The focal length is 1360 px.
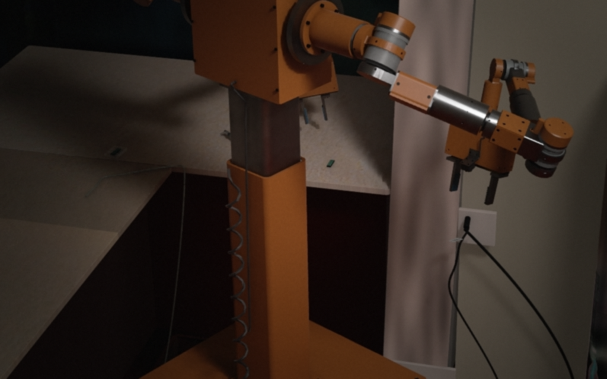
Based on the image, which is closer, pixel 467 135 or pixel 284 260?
pixel 467 135

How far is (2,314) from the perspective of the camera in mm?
3125

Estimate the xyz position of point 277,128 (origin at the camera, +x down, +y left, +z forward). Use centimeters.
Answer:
(-13.8, 5.9, 309.4)

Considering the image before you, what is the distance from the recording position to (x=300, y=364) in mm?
3427

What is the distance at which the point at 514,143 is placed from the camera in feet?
9.01

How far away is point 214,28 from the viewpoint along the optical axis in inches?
118.82

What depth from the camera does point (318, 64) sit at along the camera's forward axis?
3.02m

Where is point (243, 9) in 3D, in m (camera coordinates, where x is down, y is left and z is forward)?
(-0.386, 0.128, 2.928)

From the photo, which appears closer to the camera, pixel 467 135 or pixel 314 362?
pixel 467 135

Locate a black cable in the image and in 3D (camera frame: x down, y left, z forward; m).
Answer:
(548, 328), at (0.374, -0.654, 3.648)

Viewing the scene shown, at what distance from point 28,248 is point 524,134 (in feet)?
4.37

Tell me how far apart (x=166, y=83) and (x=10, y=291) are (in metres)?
1.25

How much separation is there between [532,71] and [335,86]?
943 millimetres

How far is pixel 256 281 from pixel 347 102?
3.369 feet

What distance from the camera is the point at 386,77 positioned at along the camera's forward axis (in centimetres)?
276.3

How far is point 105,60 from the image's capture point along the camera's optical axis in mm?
4482

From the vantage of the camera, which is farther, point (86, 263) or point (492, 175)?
point (86, 263)

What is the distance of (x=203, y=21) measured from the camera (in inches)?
119.53
